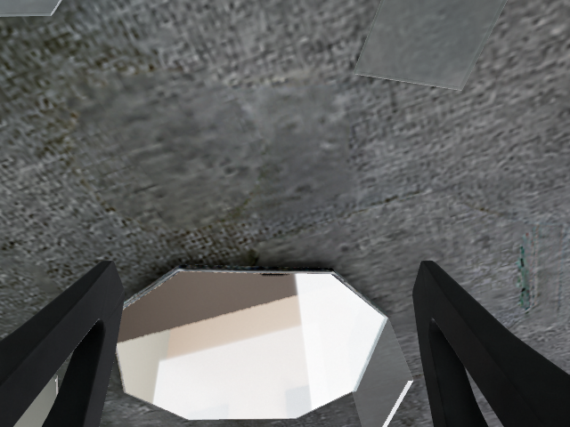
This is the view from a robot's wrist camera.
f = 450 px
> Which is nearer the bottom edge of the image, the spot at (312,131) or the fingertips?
the fingertips
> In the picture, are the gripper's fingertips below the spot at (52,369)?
no
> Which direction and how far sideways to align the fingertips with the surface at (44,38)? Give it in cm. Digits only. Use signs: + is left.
6.7
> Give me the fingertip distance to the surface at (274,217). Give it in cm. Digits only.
6.6
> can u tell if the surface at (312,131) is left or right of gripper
right
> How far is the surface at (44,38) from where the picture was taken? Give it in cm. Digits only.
13.5
